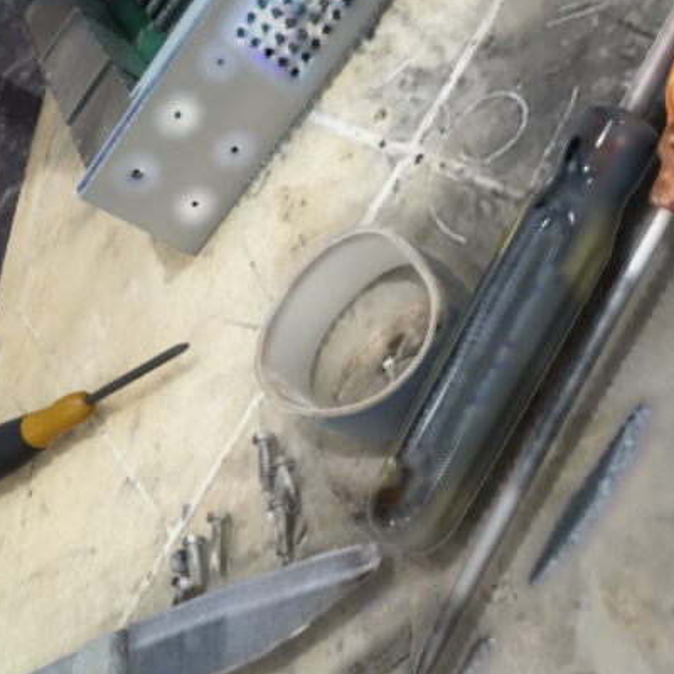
1. In three-dimensional space, how far apart are the grey knife at x=209, y=625 and the tape roll at x=324, y=282? A rough figure will do. Answer in a sentence.
They're about 8 cm apart.
2. Is the grey knife at x=209, y=625 more in the foreground than point x=524, y=524?
nope
3. I need the actual distance from point x=508, y=186 to point x=563, y=243, not the on-screen one. A rough figure will do. Tell me briefly.
Just about 5 cm.
4. Can you measure point x=48, y=379 to point x=81, y=487? A rough figure will do. Tell me briefly.
Around 6 cm, point to point.
5. How far is point x=199, y=508 located from point x=619, y=196? A rough figure will do. Tell me briefly.
roughly 13 cm
6. Which is at less depth: point x=508, y=186 or point x=81, y=487? Answer in a sentence.
Point x=508, y=186 is nearer the lens.
